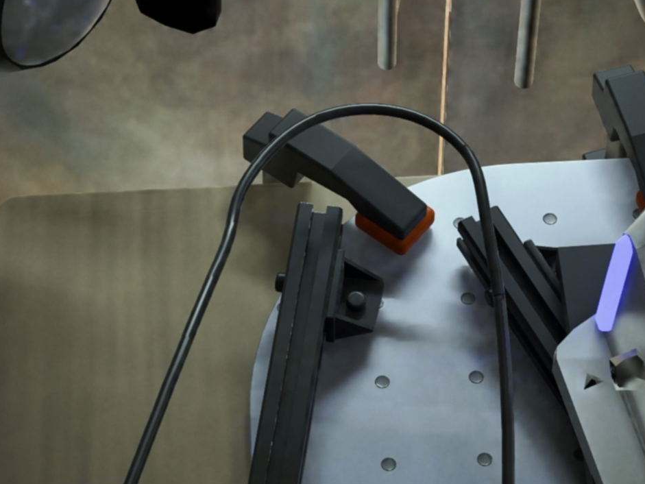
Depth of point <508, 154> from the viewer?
163.8 cm

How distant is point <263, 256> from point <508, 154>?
60.8 cm

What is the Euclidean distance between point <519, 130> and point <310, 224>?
60.4 cm

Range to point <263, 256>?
105.5 cm

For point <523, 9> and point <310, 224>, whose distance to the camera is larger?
Point <523, 9>

